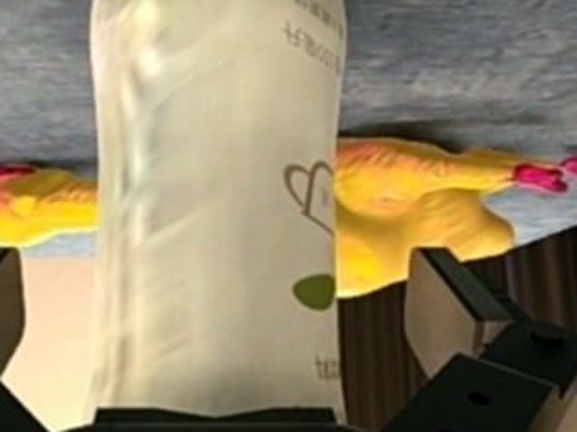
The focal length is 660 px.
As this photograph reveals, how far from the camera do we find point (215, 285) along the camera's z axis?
12.9 cm

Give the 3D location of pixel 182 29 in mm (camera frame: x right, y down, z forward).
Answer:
(-22, -39, 137)

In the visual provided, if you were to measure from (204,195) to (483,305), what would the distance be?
5.5cm

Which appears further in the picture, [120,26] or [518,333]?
[120,26]

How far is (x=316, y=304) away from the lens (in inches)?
5.49

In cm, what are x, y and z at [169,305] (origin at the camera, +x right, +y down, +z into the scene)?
(-2.3, 1.7, 12.8)

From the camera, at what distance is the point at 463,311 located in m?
0.118

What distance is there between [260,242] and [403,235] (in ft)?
0.528

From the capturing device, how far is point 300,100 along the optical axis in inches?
5.66

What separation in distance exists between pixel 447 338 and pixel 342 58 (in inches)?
2.81

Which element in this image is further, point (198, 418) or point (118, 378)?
point (118, 378)

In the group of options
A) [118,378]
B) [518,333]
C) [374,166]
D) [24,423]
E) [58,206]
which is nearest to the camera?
[24,423]

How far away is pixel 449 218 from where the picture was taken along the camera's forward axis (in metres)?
0.292

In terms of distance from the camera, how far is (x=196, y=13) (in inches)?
5.39

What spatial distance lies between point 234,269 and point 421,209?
17.2 centimetres

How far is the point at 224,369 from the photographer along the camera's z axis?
125 millimetres

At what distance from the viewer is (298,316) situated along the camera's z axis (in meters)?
0.135
